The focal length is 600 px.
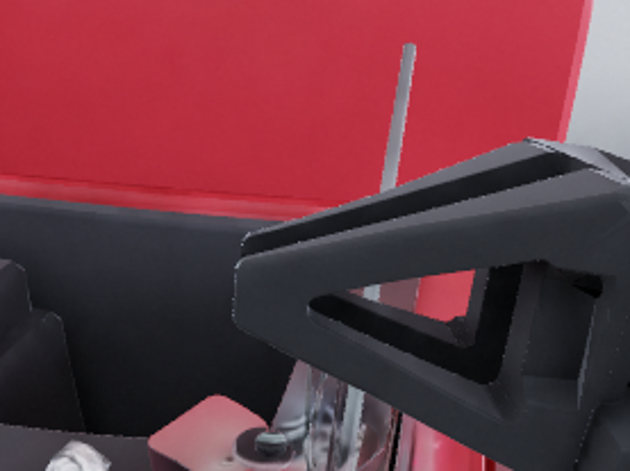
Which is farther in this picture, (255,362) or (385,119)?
(255,362)

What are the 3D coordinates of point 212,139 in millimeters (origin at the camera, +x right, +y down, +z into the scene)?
(-152, -138, 873)

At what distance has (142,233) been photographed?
37.62 inches

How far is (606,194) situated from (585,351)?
34mm

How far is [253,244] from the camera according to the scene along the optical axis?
0.443 feet

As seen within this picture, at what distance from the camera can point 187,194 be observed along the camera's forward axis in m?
1.012

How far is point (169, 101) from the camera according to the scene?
2.765ft

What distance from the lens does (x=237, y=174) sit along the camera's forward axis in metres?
0.905

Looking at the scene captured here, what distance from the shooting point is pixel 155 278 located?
98.2 centimetres

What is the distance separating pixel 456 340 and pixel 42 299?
1043 mm

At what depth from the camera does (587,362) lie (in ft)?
0.356

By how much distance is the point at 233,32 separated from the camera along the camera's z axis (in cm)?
76.2

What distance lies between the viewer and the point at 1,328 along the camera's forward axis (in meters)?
0.855

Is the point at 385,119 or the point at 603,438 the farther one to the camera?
the point at 385,119

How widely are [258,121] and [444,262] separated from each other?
758 millimetres

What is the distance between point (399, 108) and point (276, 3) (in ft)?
1.402

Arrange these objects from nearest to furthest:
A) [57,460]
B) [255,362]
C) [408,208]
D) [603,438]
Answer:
[603,438], [408,208], [57,460], [255,362]

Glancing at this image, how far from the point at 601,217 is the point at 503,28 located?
2.234 ft

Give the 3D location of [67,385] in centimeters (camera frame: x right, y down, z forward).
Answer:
(-44.4, 27.2, 99.7)

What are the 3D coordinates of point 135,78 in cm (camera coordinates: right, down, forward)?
(-26.4, -22.0, 82.7)

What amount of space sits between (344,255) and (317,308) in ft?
0.095

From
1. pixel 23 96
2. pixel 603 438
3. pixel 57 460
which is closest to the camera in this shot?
pixel 603 438

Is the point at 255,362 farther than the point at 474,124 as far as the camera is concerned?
Yes
